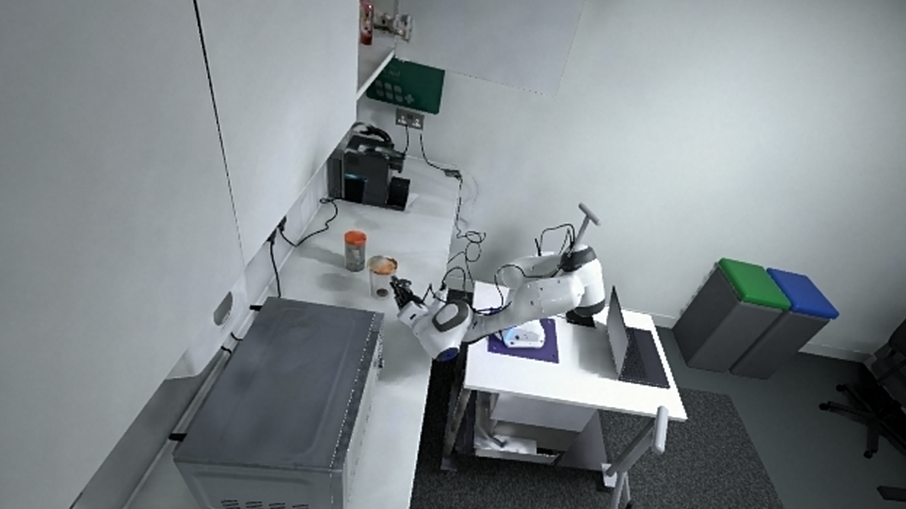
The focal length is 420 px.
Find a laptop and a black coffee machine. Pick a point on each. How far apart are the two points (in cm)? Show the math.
Laptop: pixel (649, 371), depth ≈ 179.0 cm
Black coffee machine: pixel (371, 170), depth ≈ 178.8 cm
Difference across the image ≈ 146.3 cm
Depth difference = 179.0 - 178.8 = 0.2 cm
Total distance = √(difference across the image² + depth difference²) = √(146.3² + 0.2²) = 146.3 cm
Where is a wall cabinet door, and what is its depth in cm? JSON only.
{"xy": [252, 13], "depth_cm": 47.7}
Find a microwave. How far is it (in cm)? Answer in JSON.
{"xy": [272, 397], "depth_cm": 85.6}
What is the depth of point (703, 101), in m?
2.184
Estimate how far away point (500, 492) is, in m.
2.003
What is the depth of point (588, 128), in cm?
226.9
